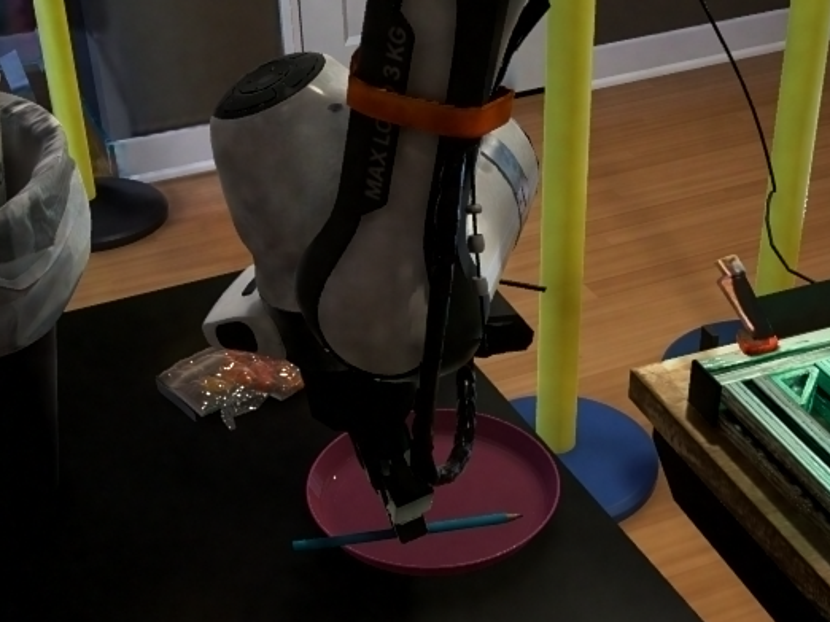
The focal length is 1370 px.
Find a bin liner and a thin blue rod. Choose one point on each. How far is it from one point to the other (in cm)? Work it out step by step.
Bin liner: at (46, 250), depth ≈ 89.1 cm
Thin blue rod: at (371, 538), depth ≈ 95.7 cm
Gap in the image plane ≈ 28.6 cm
Depth gap = 95.7 − 89.1 = 6.6 cm
Straight-line distance = √(gap in the image plane² + depth gap²) = √(28.6² + 6.6²) = 29.4 cm
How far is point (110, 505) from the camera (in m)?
1.040
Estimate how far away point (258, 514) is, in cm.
102.5
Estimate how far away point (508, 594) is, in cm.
94.6
